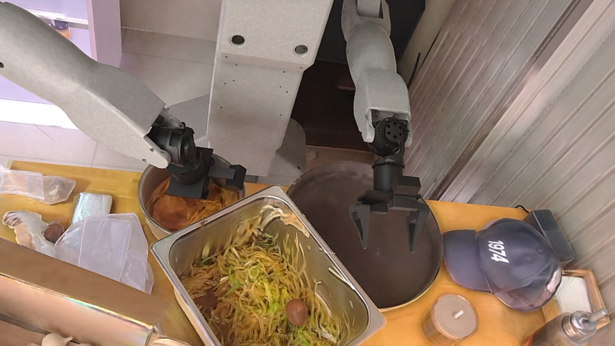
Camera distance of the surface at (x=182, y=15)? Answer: 2420 millimeters.
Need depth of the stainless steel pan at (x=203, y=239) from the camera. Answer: 986 millimeters.
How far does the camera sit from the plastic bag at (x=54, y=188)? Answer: 1054 millimeters.
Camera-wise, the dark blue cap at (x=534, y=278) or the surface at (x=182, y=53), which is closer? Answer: The dark blue cap at (x=534, y=278).
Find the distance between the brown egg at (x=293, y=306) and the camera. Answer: 996 millimeters.
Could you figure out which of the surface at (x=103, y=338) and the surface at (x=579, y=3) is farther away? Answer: The surface at (x=579, y=3).
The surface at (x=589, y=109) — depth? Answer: 1264 millimeters.
